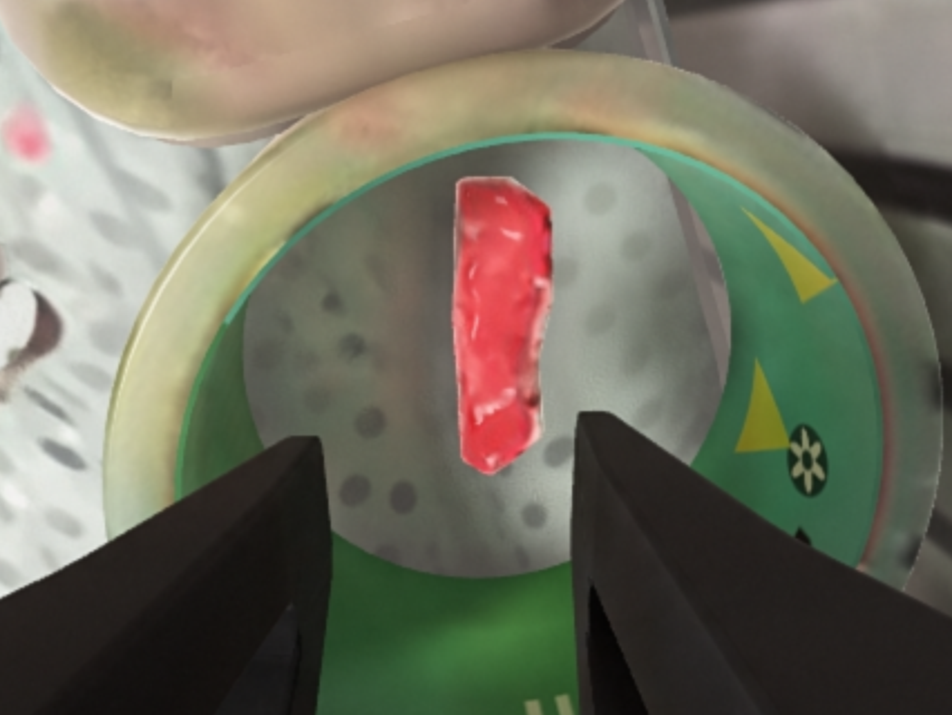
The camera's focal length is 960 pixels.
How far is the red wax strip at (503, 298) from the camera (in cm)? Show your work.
Actual span ≈ 4.3 cm
Opposite edges: (503, 177), (503, 466)
Span in the image = 466 - 177 = 289 px
Depth = focal length · actual span / span in the image = 960 · 4.3 / 289 = 14.3 cm
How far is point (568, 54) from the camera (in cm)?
8.8
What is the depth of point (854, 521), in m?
0.109
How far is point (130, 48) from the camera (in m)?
0.079
